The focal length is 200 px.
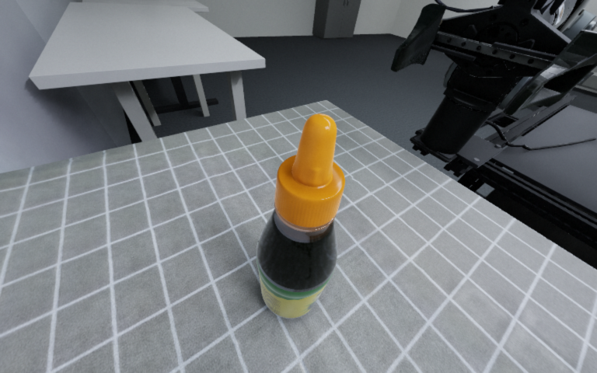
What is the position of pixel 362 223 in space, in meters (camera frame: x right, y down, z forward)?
(0.084, 0.048, 0.258)

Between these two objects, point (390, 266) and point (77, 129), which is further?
point (77, 129)

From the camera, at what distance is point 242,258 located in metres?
0.213

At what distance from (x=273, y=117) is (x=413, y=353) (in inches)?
16.41

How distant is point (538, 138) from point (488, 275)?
1.723 feet

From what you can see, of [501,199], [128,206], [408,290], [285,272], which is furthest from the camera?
[501,199]

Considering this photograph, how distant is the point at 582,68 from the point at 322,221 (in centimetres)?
25.4

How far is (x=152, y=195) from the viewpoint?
0.849ft

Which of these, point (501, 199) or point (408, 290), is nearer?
point (408, 290)

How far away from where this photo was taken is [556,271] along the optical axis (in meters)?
0.236

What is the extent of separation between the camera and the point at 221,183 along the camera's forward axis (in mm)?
282

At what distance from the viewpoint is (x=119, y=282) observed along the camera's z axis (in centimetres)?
18.7

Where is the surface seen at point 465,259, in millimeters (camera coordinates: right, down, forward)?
(199, 88, 236)

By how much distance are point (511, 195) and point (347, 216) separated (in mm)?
374

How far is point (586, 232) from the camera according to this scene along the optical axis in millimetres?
328

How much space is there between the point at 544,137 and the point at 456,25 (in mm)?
548

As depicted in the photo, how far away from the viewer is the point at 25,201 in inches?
9.28

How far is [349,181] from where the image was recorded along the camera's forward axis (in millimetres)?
311

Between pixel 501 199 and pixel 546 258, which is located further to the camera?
pixel 501 199

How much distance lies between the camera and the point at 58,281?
0.183 metres

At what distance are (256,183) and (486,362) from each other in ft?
0.981

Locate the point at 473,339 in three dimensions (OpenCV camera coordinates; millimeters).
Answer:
(161, 140, 182)

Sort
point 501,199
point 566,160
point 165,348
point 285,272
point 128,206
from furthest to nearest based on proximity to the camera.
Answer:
point 501,199 > point 566,160 > point 128,206 > point 165,348 > point 285,272
